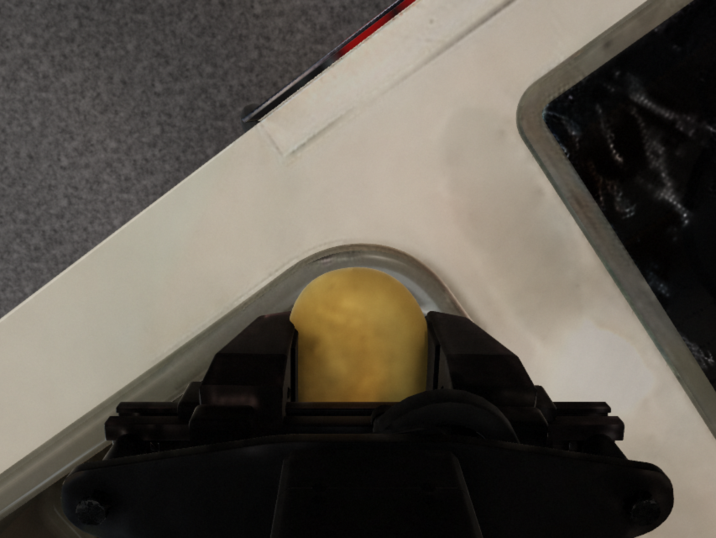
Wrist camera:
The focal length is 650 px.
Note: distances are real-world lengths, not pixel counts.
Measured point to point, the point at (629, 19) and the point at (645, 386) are 13.1 cm apart.
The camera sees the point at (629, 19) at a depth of 21.4 cm.
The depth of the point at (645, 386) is 24.9 cm.
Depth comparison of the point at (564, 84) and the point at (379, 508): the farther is the point at (564, 84).
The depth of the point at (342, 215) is 23.1 cm.
